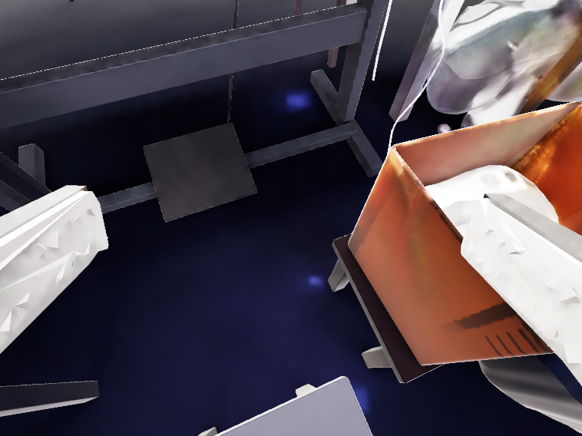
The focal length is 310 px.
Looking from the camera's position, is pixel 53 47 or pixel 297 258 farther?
pixel 53 47

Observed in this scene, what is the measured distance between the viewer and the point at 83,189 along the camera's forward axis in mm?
68

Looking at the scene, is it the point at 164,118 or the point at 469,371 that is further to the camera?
the point at 164,118

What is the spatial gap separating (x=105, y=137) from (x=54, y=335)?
639 millimetres

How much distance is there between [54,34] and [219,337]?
4.726 ft

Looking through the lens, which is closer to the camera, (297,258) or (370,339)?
(370,339)

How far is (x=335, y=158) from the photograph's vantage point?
102.8 cm

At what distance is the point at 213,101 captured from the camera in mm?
1130

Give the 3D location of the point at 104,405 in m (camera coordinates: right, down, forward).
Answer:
(-0.428, 0.430, 0.699)

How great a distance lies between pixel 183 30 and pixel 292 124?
0.704 m

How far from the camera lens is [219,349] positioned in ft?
2.486

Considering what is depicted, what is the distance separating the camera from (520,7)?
33.70 inches

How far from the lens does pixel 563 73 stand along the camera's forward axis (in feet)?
2.845

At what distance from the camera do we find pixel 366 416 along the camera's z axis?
70.3cm

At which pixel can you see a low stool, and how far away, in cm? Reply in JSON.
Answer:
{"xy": [383, 323], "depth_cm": 53.5}

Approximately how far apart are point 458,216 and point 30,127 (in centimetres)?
133.4

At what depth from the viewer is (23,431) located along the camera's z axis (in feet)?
2.211

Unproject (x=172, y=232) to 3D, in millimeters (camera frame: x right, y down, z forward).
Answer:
(-347, 41, 894)
